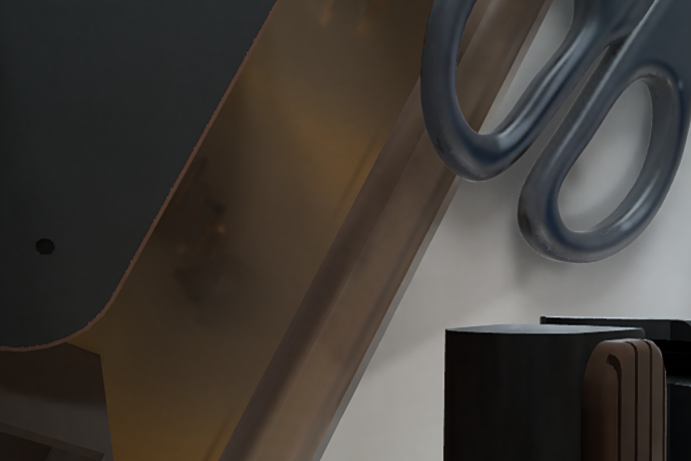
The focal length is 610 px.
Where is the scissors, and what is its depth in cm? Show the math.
Position in the image: (672, 32)
Edges: (567, 33), (567, 262)
Apparent span = 262 − 33 = 229 px
Real span ≈ 4.3 cm
Distance = focal length × real span ÷ apparent span = 610 × 4.3 ÷ 229 = 11.5 cm
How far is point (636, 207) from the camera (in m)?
0.127
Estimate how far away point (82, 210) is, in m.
0.465
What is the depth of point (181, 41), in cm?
48.0
